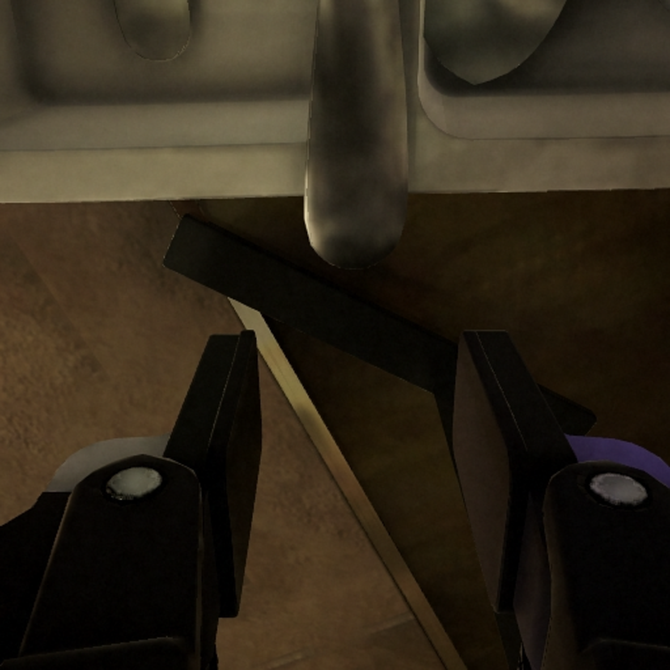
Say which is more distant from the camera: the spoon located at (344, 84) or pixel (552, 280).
Pixel (552, 280)
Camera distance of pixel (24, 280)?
Roughly 95.0cm
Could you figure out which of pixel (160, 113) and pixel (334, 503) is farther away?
Pixel (334, 503)
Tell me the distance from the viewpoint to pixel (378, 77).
Roughly 11.6cm
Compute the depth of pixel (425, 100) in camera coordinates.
Roughly 13.4cm
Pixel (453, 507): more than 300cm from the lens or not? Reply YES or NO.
NO
